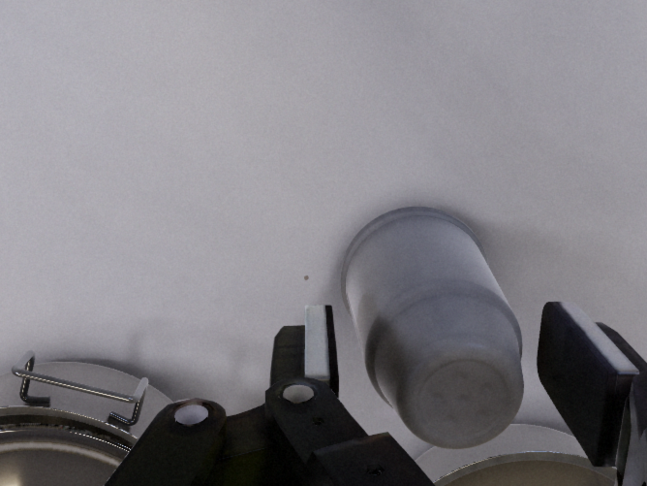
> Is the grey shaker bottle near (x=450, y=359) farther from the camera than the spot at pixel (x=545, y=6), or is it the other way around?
the spot at pixel (x=545, y=6)
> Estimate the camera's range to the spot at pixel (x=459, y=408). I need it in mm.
147 millimeters
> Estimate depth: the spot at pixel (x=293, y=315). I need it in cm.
21.7 centimeters
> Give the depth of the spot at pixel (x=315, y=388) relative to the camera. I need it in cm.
12.3 centimeters
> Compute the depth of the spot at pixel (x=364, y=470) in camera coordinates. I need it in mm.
93 millimeters
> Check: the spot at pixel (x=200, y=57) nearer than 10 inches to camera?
yes
